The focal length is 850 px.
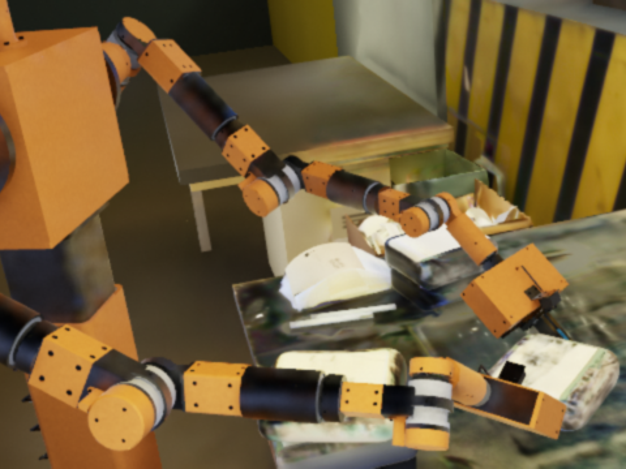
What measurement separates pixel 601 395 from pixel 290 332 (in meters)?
0.561

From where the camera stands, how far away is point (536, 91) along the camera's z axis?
280.8 centimetres

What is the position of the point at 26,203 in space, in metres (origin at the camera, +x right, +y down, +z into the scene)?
(-0.391, -0.042, 1.176)

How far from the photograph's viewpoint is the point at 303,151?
2510 millimetres

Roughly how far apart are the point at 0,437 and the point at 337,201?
1.707 meters

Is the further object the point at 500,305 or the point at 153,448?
the point at 153,448

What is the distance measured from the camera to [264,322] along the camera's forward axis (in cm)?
154.8

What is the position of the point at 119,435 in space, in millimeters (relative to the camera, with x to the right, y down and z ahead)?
(-198, 206, 876)

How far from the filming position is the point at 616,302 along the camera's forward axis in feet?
4.824

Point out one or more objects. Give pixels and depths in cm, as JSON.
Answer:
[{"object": "white cylinder", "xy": [381, 309], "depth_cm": 152.7}]

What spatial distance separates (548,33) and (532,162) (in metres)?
0.469

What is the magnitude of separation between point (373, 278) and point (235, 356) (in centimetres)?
143.5

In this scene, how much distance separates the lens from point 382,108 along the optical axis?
2.850m

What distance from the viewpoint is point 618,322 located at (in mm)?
1410

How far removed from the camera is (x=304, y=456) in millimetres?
1024

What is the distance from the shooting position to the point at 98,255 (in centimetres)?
137.5

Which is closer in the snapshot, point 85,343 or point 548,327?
point 85,343

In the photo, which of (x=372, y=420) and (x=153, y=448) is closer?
(x=372, y=420)
